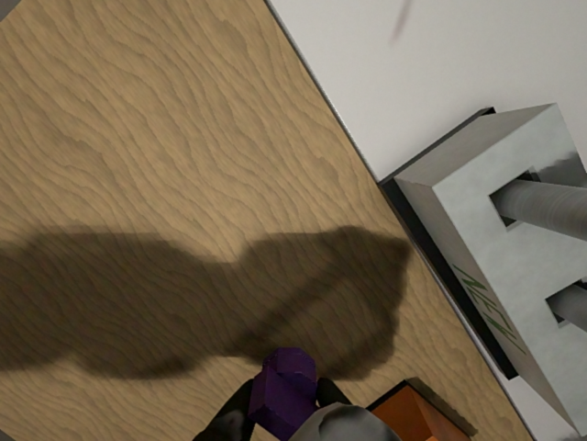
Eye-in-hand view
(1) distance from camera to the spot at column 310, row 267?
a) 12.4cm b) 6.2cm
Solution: a
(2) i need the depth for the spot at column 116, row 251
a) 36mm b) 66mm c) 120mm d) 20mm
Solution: c
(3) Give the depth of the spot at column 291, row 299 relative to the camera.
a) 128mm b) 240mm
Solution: a
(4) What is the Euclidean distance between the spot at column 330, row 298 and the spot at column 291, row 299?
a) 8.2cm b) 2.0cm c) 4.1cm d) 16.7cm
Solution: b
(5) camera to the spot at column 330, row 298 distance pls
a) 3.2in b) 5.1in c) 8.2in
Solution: b
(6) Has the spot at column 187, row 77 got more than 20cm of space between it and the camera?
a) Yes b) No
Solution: b
